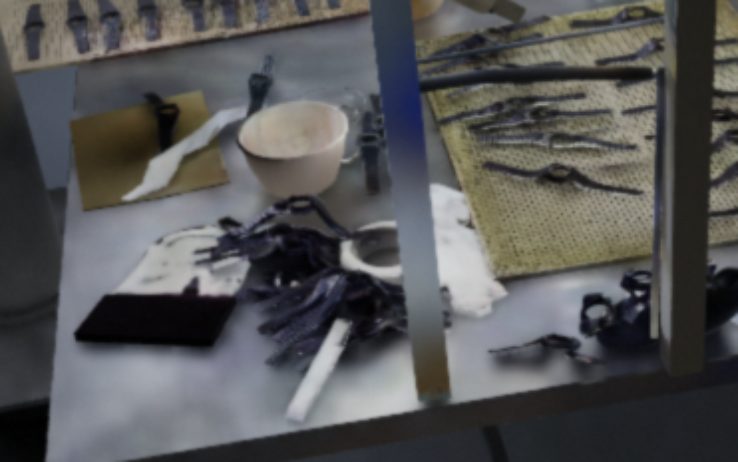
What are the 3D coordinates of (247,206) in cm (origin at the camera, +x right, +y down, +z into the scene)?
(-15.8, -3.2, 180.8)

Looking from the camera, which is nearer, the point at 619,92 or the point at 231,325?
the point at 231,325

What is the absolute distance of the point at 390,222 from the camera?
1.695 metres

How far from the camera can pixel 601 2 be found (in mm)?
2178

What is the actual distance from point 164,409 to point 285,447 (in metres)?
0.144

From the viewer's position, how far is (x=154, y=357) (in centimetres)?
157.1

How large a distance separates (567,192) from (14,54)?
0.986 m

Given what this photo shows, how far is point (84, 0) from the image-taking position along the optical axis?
238.0cm

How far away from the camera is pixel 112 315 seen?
1.623 m

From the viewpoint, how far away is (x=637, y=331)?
58.13 inches

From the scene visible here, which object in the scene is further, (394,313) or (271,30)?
(271,30)

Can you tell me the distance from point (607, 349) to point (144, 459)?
0.505 m

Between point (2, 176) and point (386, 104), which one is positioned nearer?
point (386, 104)

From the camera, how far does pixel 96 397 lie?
152.4 centimetres

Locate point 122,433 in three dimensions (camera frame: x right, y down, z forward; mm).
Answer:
(-261, 214, 1471)

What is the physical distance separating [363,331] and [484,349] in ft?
0.453

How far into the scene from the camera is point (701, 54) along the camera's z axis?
1244 mm

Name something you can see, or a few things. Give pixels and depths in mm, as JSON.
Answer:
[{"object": "beige bowl", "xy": [267, 142], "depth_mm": 1866}]
